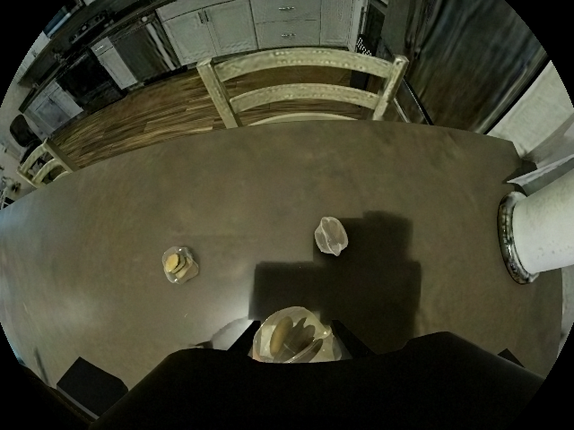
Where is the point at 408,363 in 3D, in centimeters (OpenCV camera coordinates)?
(1.2, 1.5, 1.5)

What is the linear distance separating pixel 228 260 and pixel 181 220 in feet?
0.30

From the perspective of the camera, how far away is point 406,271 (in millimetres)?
232

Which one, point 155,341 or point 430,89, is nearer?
point 155,341

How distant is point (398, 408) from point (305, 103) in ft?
5.72

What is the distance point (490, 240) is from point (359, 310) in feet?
0.85

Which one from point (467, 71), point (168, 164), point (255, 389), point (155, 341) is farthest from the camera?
point (467, 71)

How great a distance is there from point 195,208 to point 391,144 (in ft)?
1.02

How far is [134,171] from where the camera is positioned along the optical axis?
308 millimetres

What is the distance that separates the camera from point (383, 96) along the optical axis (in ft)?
1.35

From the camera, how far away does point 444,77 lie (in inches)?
17.07

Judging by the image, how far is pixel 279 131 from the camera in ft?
1.01

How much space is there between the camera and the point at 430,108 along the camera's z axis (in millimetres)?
556

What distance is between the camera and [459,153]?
0.28 metres

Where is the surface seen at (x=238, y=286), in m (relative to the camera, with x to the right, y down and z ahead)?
(-0.059, 0.086, 0.241)

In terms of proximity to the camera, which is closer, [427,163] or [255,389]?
[255,389]

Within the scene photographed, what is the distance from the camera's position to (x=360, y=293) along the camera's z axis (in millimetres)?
229

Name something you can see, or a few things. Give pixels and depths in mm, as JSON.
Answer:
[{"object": "light wooden chair", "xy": [297, 57], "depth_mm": 379}, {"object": "paper towel holder", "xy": [511, 257], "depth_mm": 199}, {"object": "clear plastic food container", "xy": [178, 270], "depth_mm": 223}]
